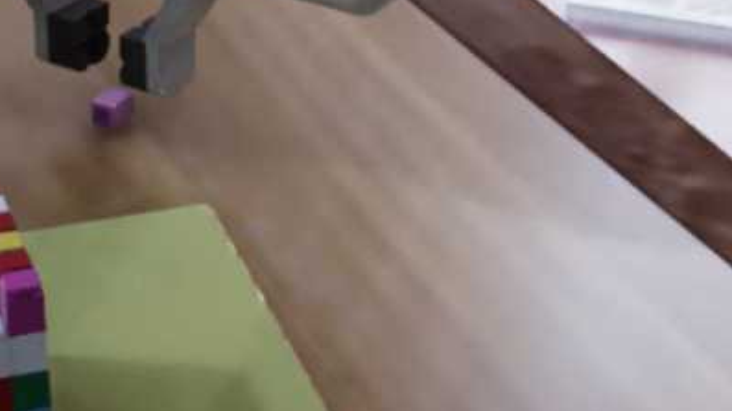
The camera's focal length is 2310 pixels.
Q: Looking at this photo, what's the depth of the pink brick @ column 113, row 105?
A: 0.679 m from the camera.
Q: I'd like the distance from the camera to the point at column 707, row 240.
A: 0.658 m or so.
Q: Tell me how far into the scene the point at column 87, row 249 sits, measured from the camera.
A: About 0.617 m.
